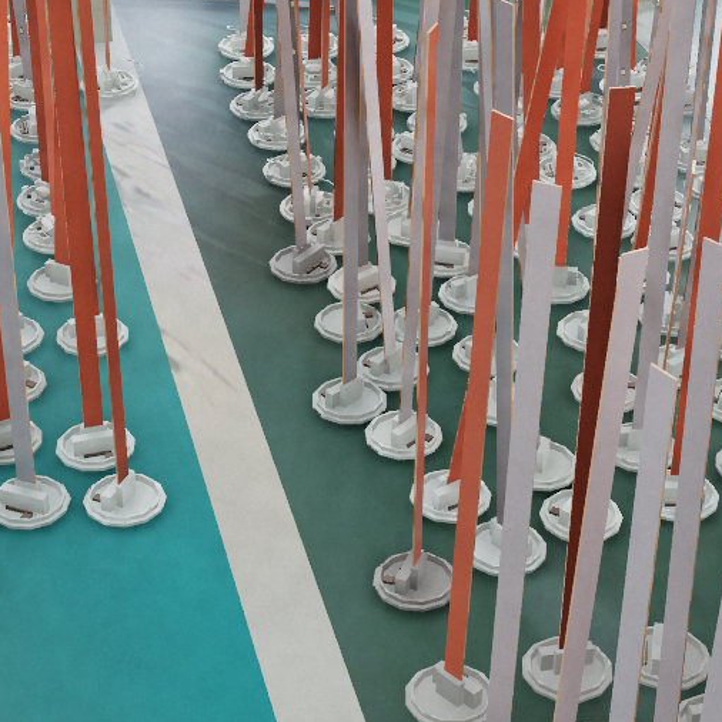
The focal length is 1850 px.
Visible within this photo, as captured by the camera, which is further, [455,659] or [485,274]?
[455,659]

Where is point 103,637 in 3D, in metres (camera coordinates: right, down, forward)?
(-0.120, 0.129, 0.864)

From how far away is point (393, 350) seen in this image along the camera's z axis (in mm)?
1039

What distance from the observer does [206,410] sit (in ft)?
3.33

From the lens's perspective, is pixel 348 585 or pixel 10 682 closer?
pixel 10 682

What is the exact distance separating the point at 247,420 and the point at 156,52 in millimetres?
487

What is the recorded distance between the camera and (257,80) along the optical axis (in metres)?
1.31

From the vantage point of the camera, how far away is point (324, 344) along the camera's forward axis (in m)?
1.07

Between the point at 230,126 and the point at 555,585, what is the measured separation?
1.717ft

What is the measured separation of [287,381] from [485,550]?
0.18m

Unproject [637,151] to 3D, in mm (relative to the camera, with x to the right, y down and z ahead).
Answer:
(151, -114, 1010)

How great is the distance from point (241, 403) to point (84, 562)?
0.504 feet

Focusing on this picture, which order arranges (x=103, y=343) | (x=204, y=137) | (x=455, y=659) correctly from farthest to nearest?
(x=204, y=137) > (x=103, y=343) > (x=455, y=659)

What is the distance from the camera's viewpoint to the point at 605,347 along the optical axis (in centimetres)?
75.4

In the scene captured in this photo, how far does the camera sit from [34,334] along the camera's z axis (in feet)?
3.52

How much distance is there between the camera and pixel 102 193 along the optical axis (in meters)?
0.85

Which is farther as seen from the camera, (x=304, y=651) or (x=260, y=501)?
(x=260, y=501)

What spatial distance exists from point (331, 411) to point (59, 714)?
25.5 cm

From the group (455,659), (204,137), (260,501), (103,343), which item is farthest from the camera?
(204,137)

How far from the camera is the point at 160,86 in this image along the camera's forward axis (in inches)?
53.35

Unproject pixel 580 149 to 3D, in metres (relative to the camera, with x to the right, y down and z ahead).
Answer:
(0.152, -0.147, 1.281)

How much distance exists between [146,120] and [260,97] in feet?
0.27

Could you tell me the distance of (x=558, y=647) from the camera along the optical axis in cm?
83.9
